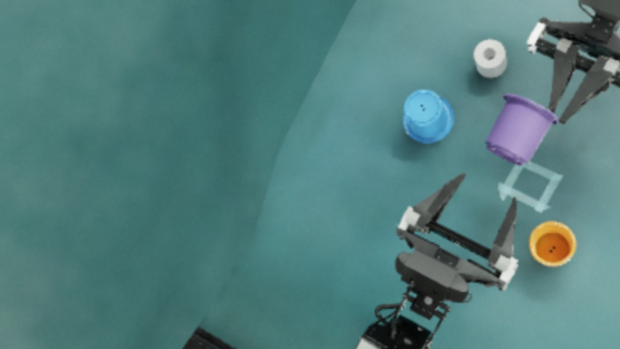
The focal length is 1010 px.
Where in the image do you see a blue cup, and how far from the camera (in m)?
(421,124), 1.471 m

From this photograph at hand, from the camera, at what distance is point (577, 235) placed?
1.460 meters

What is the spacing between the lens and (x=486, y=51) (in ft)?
4.934

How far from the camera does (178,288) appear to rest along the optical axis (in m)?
1.485

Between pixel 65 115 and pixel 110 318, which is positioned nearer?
pixel 65 115

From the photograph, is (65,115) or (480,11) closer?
(65,115)

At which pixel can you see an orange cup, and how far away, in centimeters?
[560, 232], 144.2 centimeters

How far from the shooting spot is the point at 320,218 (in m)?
1.549

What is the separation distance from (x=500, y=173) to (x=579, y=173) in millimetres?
107

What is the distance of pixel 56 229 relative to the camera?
1.158 m

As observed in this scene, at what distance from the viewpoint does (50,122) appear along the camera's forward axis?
1.047 metres

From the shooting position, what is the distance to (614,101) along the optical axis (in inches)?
58.47

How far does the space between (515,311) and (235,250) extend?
42.1 centimetres

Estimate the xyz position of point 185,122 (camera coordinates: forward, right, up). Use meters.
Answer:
(1.335, -0.165, 0.069)

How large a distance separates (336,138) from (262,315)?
0.295 metres

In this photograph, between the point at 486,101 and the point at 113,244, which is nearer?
the point at 113,244

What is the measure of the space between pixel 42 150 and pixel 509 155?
1.923 feet

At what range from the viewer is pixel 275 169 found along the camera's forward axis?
158.1 centimetres

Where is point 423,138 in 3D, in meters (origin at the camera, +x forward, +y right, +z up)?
(1.535, 0.168, 0.054)

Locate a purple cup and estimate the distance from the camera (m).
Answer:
(523, 135), 1.294 m
